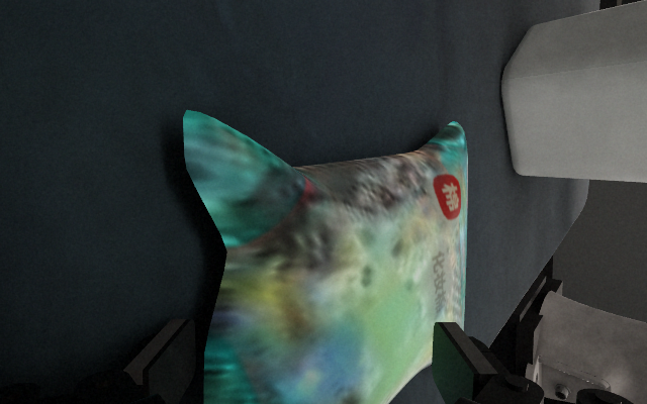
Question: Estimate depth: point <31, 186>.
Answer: About 0.108 meters from the camera.

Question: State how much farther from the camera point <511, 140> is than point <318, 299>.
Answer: About 0.254 meters further away.

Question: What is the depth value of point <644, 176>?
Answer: Maybe 0.357 meters.

